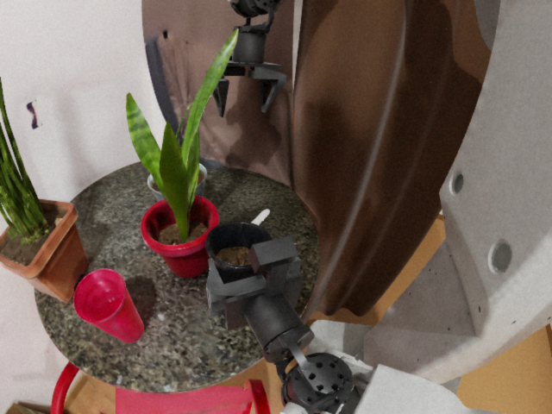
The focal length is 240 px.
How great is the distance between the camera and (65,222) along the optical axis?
1.046 feet

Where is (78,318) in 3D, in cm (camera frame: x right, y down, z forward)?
(-38.7, 21.8, 32.5)

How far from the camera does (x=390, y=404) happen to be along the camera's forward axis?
15.0cm

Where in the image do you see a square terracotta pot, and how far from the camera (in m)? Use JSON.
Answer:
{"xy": [40, 261], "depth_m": 0.251}

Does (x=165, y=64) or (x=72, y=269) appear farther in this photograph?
(x=165, y=64)

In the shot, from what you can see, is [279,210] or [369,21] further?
[279,210]

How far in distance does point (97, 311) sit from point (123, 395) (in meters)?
0.427

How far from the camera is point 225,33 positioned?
0.491 m

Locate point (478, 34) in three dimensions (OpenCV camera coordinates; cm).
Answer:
(49.7, -42.3, 33.5)

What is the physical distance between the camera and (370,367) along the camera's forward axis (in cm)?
19.8

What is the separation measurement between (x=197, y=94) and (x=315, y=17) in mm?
316

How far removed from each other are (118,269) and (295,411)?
449 mm

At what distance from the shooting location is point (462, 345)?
0.688 feet

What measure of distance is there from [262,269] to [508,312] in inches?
10.43

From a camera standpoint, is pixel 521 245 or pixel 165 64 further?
pixel 165 64

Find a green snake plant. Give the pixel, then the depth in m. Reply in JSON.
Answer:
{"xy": [177, 185], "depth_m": 0.312}

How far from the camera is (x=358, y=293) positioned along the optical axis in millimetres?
1035

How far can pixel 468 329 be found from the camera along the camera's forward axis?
0.688 feet

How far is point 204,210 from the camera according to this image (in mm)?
450
